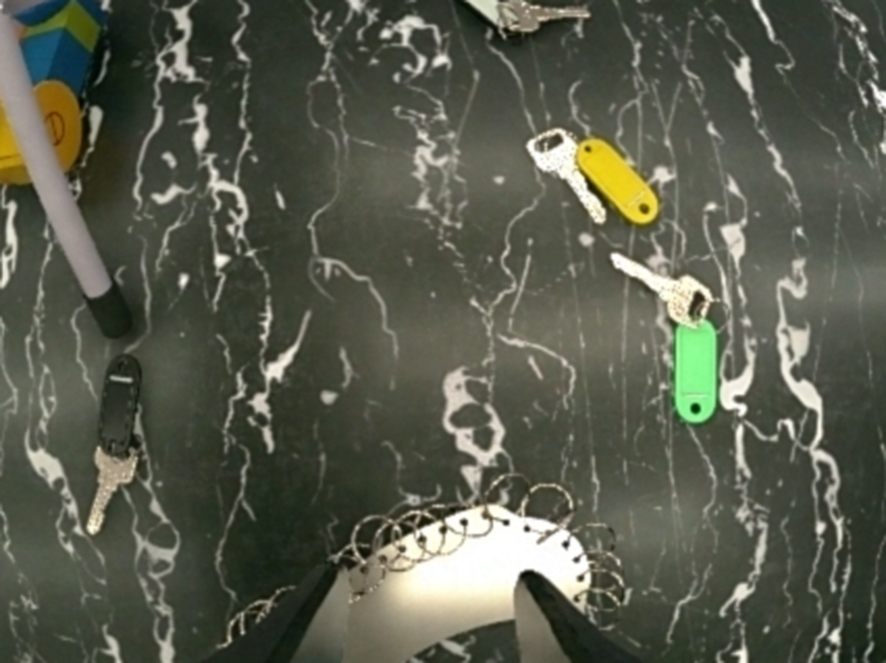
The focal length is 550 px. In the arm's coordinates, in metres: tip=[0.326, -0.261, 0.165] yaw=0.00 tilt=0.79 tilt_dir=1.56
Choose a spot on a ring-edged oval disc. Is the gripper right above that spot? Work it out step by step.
Ring-edged oval disc: at (410, 593)
Spot straight below the gripper: (431, 491)
Gap right in the image ~ -0.009 m
Gap up in the image ~ -0.045 m
Image right, in the arm's axes = (cos(yaw), sin(yaw)) = (cos(0.00), sin(0.00)) = (1.000, 0.000)
Image up, in the arm's axes = (-sin(yaw), cos(yaw)) = (0.000, 1.000)
Move = gap right * image right + gap up * image up = -0.009 * (1.000, 0.000) + (-0.045) * (0.000, 1.000) = (-0.009, -0.045) m
Target = tip + move = (0.326, -0.261) + (-0.009, -0.045) = (0.317, -0.306) m
Length of the move = sqrt((-0.009)**2 + (-0.045)**2) = 0.046 m
Lined up (within 0.02 m)? 0.046 >= 0.02, so no
